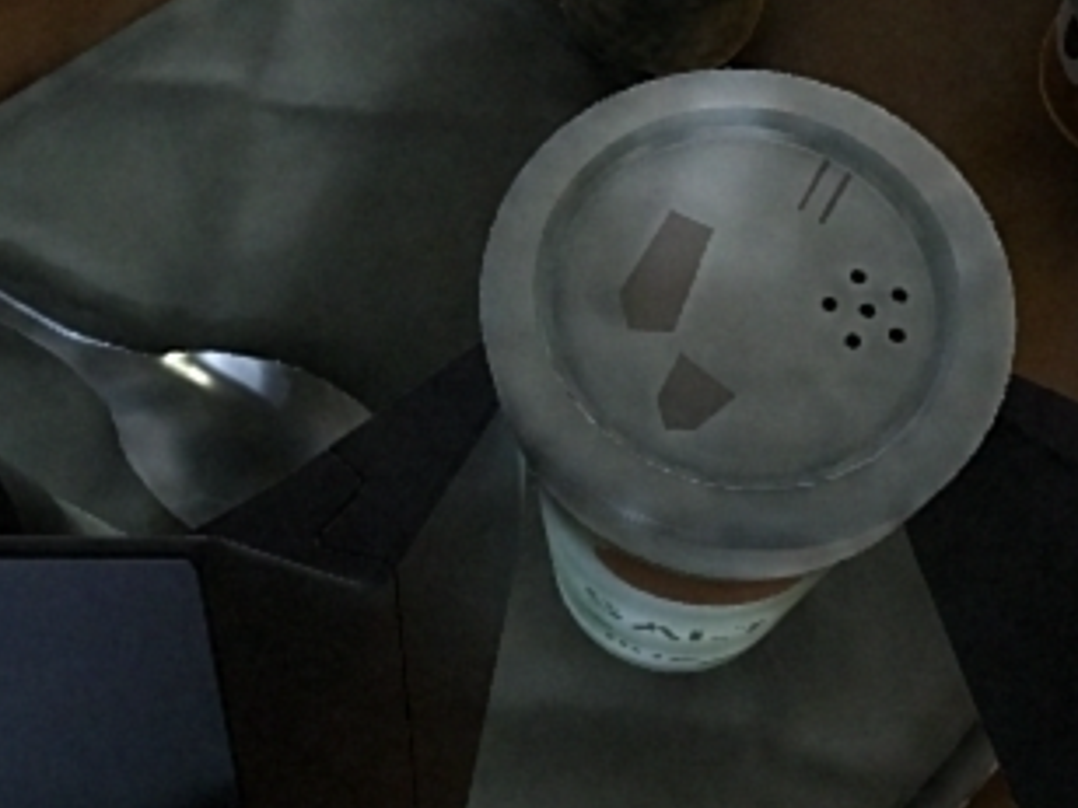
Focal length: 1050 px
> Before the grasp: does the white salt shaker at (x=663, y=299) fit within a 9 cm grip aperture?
Yes.
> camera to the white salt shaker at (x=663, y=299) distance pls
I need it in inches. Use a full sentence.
From where the picture was taken, the white salt shaker at (x=663, y=299) is about 3.2 in away.
